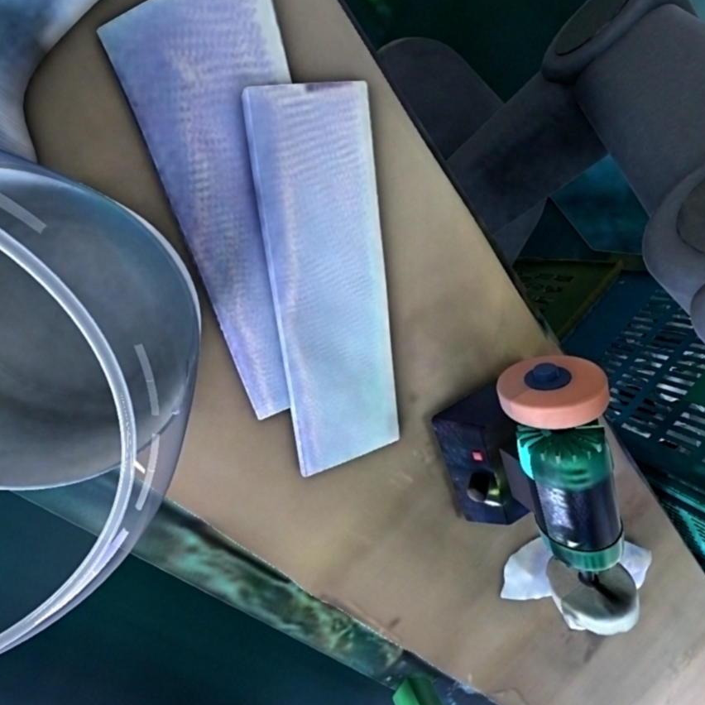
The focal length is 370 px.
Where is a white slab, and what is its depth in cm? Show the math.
Location: (344, 276)
Endpoints: (304, 83), (339, 464)
Apparent size = √((339 - 304)² + (464 - 83)²) = 383 px
Real size ≈ 30.2 cm
Distance = focal length × real size / apparent size = 370 × 30.2 / 383 = 29.2 cm
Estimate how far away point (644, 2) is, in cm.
44.5
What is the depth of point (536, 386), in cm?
27.8
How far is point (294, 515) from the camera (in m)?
0.35
